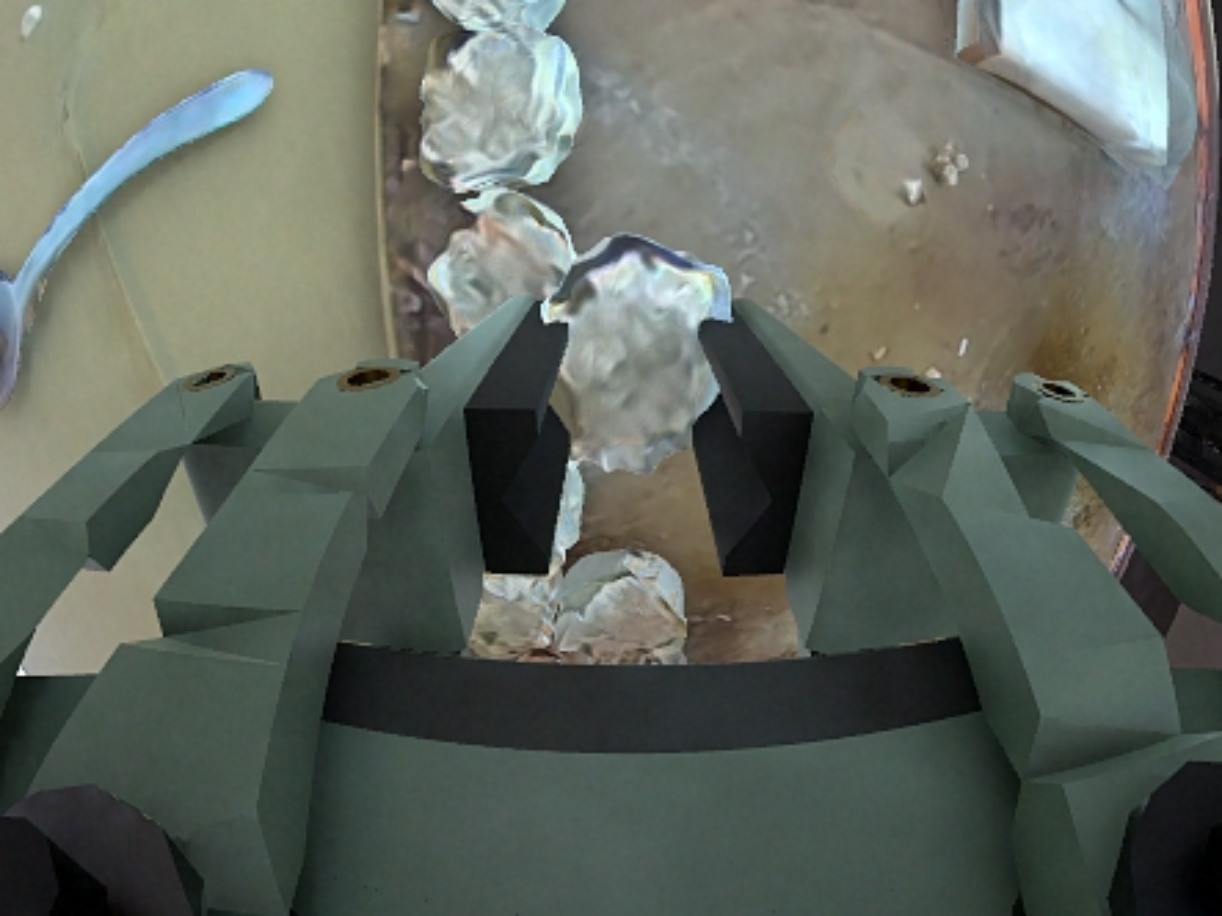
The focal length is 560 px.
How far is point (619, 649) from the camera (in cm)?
15.8
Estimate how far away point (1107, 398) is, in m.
0.158
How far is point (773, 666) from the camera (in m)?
0.024
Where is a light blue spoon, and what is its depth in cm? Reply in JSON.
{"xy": [191, 117], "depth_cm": 11.7}
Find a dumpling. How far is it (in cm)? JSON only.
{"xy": [649, 296], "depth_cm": 8.7}
